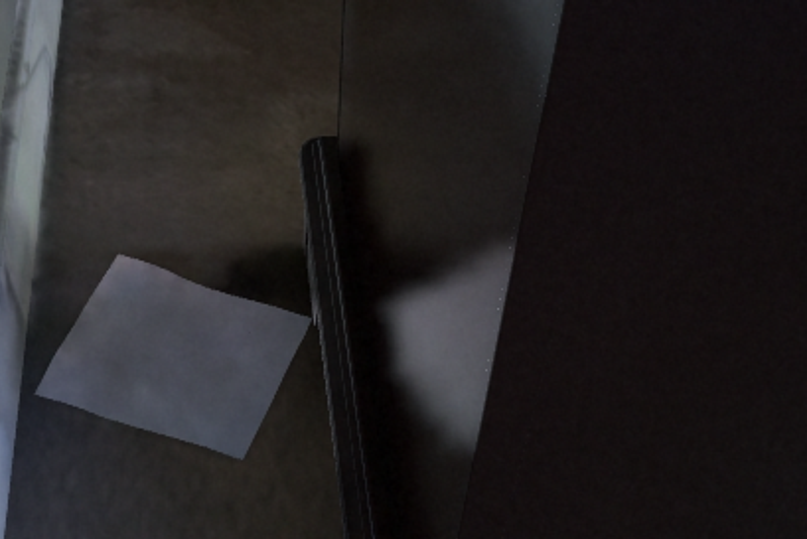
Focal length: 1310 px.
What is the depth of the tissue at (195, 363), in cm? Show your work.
Actual span ≈ 17.0 cm
Edges: (75, 323), (276, 390)
Span in the image = √((276 − 75)² + (390 − 323)²) = 212 px
Depth = focal length × actual span ÷ span in the image = 1310 × 17.0 ÷ 212 = 105.0 cm
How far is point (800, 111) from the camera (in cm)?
37.6
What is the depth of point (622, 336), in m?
0.450
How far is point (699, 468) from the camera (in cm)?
52.4
